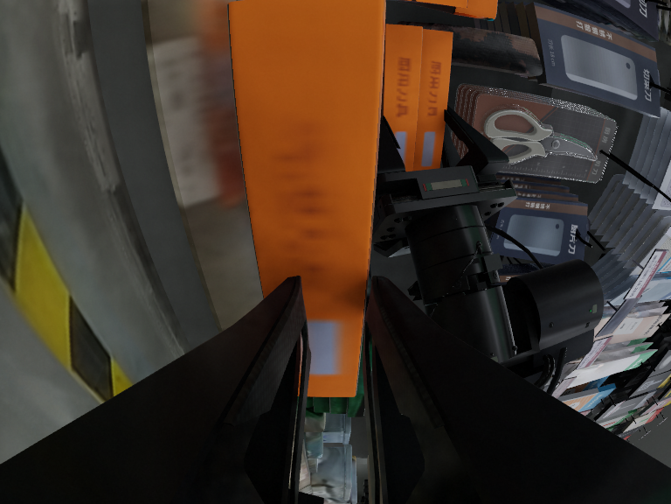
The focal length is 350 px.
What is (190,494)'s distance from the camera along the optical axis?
23 mm

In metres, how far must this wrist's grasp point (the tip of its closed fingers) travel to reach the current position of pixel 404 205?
0.129

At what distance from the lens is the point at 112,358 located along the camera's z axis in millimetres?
225

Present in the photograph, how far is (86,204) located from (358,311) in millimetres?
213

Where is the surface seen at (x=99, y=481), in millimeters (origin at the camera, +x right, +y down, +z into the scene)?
(-20, 20, 21)

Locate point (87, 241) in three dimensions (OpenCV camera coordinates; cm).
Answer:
(-17.4, -0.8, 20.2)

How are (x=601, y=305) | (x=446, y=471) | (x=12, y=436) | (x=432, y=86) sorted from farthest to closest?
(x=432, y=86)
(x=601, y=305)
(x=12, y=436)
(x=446, y=471)

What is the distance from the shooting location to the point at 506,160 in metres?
0.225

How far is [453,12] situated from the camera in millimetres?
172

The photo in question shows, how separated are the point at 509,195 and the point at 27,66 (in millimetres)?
316

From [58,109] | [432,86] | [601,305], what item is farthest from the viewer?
[432,86]

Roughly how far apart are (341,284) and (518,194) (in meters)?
0.493

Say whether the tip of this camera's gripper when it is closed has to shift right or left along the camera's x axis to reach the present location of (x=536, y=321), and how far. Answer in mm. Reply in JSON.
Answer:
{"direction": "right", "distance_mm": 133}

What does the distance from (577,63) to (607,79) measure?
5.2 cm

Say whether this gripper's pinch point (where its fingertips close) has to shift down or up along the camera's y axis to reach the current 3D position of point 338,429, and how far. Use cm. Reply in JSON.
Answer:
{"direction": "down", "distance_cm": 39.3}

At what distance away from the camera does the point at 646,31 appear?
257 millimetres

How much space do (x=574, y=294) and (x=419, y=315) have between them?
197 millimetres

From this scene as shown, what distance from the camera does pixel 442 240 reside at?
0.214 meters

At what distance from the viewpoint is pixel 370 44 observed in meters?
0.055

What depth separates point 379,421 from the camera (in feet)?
0.240

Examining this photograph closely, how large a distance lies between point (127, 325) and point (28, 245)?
127 millimetres

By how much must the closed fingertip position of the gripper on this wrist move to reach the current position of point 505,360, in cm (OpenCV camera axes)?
(11.1, 5.8, 10.8)

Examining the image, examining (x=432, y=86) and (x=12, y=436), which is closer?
(x=12, y=436)

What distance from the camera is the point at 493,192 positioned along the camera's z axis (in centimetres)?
21.7

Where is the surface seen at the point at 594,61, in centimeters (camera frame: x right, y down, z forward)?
(30.1, -22.1, 28.4)

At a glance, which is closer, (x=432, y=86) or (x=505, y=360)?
(x=505, y=360)

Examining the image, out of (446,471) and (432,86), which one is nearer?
(446,471)
